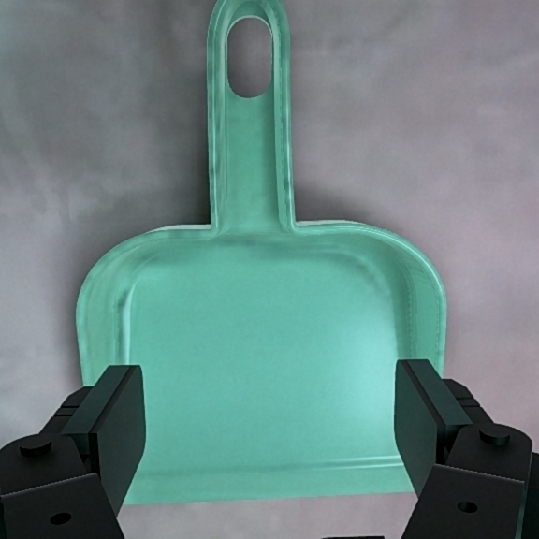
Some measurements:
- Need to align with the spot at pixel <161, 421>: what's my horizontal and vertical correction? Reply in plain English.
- Needs 1.9in to the left and 2.3in down to point at the spot at pixel <161, 421>.
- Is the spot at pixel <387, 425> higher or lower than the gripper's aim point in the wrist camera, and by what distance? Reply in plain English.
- A correction of 2.4in down.
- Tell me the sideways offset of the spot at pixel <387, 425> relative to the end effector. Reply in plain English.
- 2.0in to the right, more or less.
